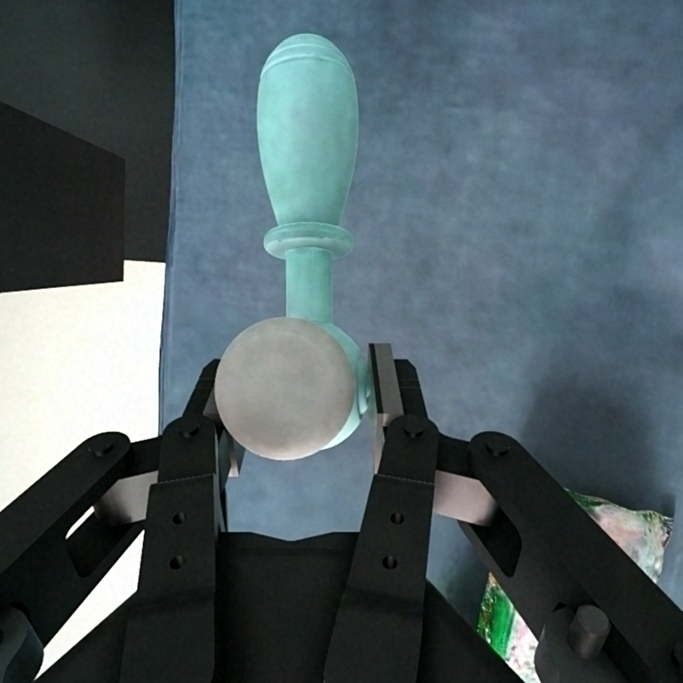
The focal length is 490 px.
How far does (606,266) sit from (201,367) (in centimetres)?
21.6

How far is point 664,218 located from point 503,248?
0.265ft

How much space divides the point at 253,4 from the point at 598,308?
8.86 inches

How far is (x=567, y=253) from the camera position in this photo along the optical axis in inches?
9.81

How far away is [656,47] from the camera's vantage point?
234 mm

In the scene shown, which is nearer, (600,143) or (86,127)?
(600,143)

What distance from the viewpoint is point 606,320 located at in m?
0.255

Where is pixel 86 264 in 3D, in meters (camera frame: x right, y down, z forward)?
(-0.258, -0.078, 0.499)

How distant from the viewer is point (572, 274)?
0.823 feet

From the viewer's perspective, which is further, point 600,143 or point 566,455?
point 566,455

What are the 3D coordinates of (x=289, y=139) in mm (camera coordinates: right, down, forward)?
(-15, -58, 141)

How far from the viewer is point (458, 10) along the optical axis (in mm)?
232

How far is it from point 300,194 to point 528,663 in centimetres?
24.1

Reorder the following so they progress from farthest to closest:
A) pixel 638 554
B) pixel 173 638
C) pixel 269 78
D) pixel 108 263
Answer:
pixel 108 263
pixel 638 554
pixel 269 78
pixel 173 638

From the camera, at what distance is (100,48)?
2.388 ft

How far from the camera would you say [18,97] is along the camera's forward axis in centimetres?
74.0

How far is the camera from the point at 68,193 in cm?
45.6
